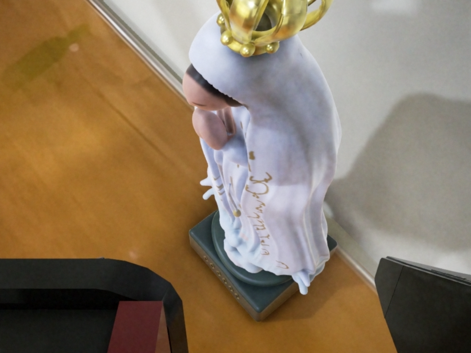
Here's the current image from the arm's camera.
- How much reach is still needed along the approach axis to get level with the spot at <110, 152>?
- 23 cm
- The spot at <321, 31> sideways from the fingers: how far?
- right 4 cm
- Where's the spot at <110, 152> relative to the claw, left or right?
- left
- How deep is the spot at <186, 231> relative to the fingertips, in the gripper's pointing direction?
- 17 cm
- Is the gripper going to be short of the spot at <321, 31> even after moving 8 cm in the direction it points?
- yes
